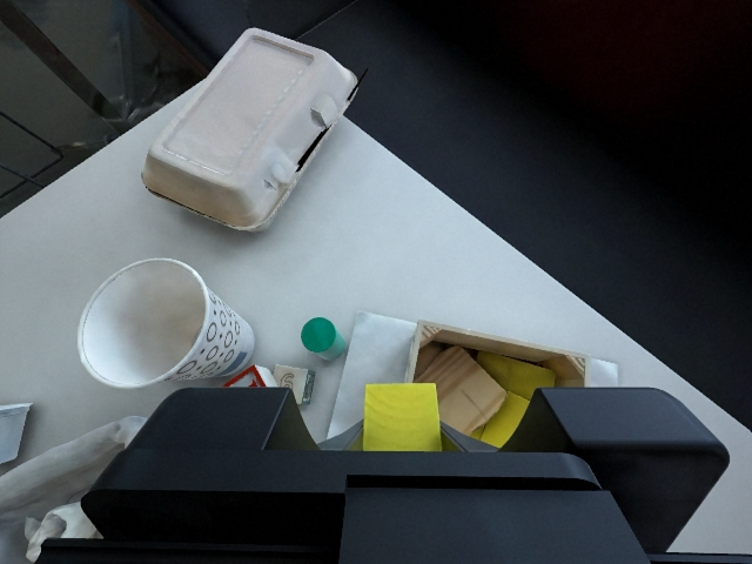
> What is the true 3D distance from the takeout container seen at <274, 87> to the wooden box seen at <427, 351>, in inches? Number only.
12.0
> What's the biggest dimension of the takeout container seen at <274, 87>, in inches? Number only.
8.4
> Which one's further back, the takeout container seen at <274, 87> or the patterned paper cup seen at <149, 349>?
takeout container
